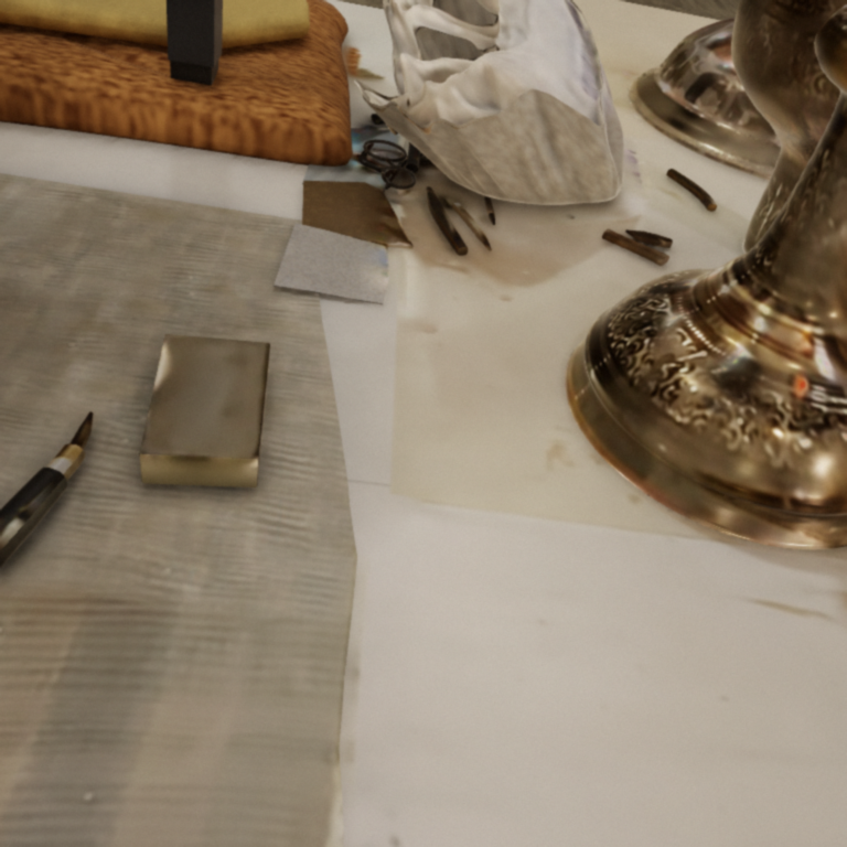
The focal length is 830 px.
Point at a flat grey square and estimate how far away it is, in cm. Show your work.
Location: (353, 264)
Endpoints: (284, 254), (389, 279)
Size in the image = sqrt((389 - 284)^2 + (279 - 254)^2) = 108 px
Physical size: about 8.5 cm
Distance from the camera = focal length * physical size / size in the image = 830 * 8.5 / 108 = 65.3 cm
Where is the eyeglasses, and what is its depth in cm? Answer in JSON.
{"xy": [395, 180], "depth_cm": 77.9}
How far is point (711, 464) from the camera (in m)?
0.507
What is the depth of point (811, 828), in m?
0.381
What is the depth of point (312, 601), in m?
0.424
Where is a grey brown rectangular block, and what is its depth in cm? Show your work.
Location: (181, 443)
Endpoints: (148, 407), (263, 418)
Size in the image = sqrt((263 - 148)^2 + (418 - 407)^2) = 116 px
Physical size: about 6.4 cm
Distance from the camera = focal length * physical size / size in the image = 830 * 6.4 / 116 = 45.8 cm
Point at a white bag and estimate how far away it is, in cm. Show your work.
Location: (532, 118)
Endpoints: (366, 102), (612, 102)
Size in the image = 612 - 366 = 246 px
Physical size: about 22.4 cm
Distance from the camera = focal length * physical size / size in the image = 830 * 22.4 / 246 = 75.6 cm
